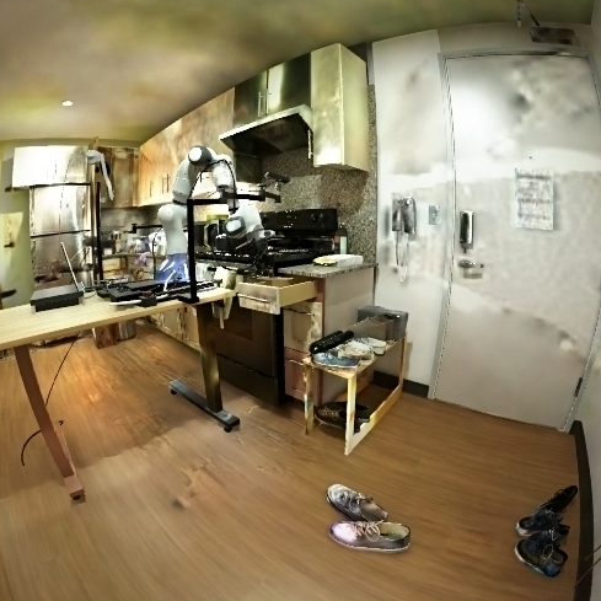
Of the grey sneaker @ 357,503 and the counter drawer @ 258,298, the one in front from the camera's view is the grey sneaker.
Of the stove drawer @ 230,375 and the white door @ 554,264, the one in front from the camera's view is the white door.
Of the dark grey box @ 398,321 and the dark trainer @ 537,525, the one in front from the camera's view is the dark trainer.
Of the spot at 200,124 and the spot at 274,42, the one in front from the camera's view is the spot at 274,42.
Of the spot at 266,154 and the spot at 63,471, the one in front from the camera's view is the spot at 63,471.
